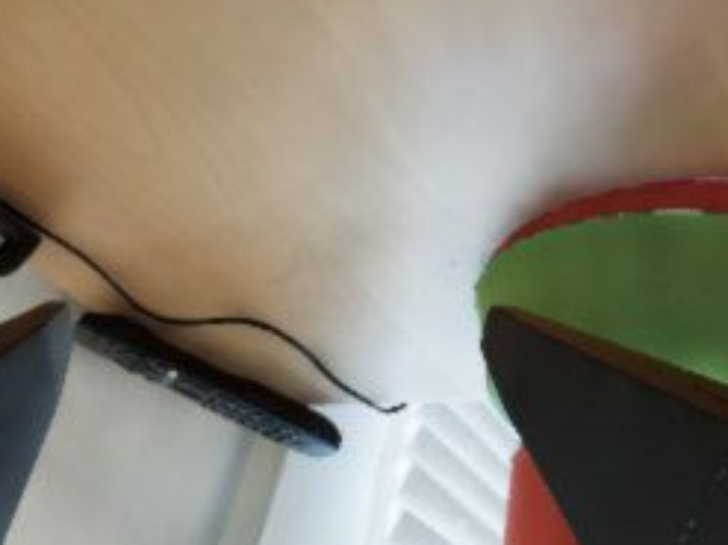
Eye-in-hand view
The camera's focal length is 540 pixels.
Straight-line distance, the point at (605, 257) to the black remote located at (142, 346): two hundred sixty-nine millimetres.
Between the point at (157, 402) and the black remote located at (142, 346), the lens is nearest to the black remote located at (142, 346).
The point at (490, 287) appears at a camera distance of two hundred twenty-two millimetres.
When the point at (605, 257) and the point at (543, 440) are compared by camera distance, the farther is the point at (605, 257).
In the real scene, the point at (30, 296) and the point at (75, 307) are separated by thirty-five millimetres, point to point.
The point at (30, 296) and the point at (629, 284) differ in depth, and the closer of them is the point at (629, 284).
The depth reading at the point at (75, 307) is three hundred sixty-six millimetres.
